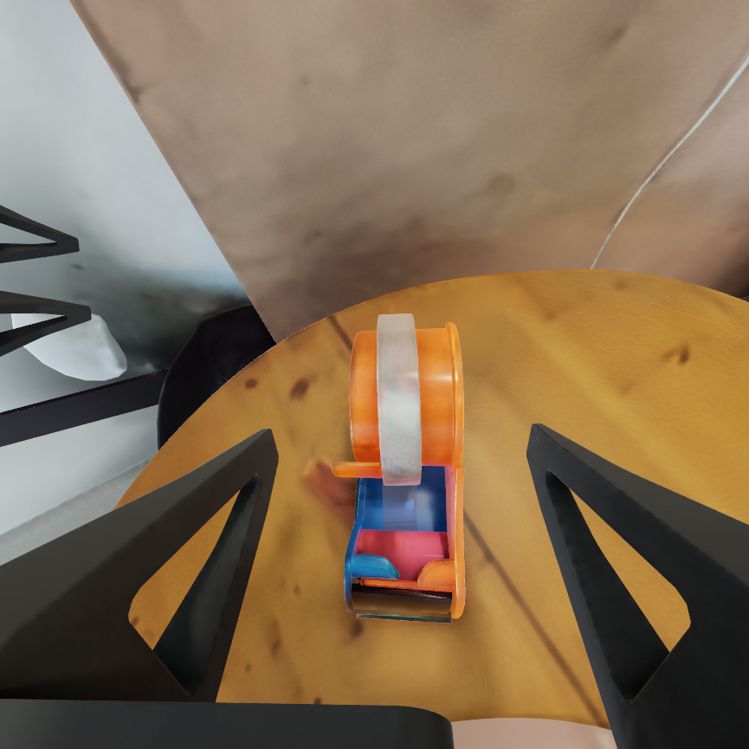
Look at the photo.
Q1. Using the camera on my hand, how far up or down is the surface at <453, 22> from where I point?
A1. up: 19.2 cm

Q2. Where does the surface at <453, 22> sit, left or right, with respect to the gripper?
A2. right

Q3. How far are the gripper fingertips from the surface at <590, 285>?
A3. about 25.6 cm

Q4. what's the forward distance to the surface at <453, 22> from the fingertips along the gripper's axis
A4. about 31.8 cm

